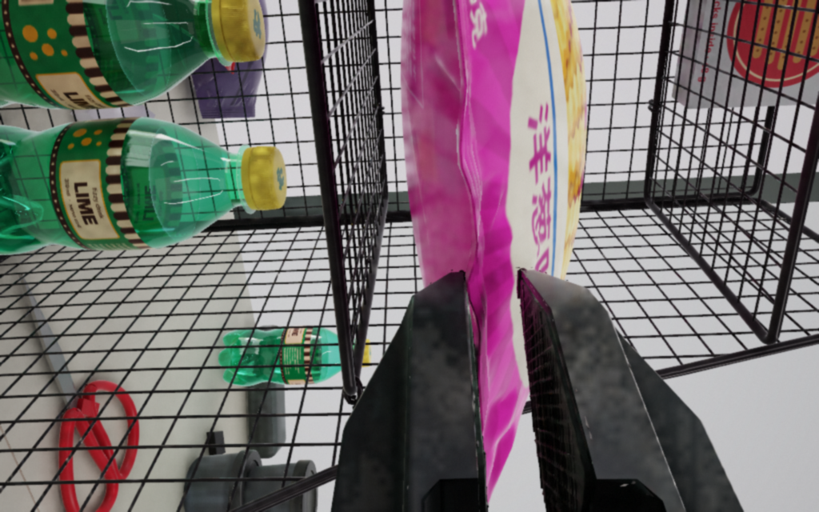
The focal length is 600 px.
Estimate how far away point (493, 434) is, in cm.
12.0
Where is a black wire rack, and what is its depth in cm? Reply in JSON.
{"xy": [312, 46], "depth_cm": 12.7}
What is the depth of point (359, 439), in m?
0.07
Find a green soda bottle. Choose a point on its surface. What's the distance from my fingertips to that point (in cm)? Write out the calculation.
Where the fingertips would meet: at (482, 281), depth ~ 10.6 cm
Green soda bottle: at (185, 191), depth ~ 26.2 cm
Forward = object depth - fingertip depth = 26.2 - 10.6 = 15.6 cm
Right of the fingertips ~ -11.0 cm
Down from the fingertips ~ -3.3 cm
Total distance = sqrt(forward**2 + right**2 + down**2) = sqrt(15.6**2 + (-11.0)**2 + (-3.3)**2) = 19.4 cm
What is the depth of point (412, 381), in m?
0.07
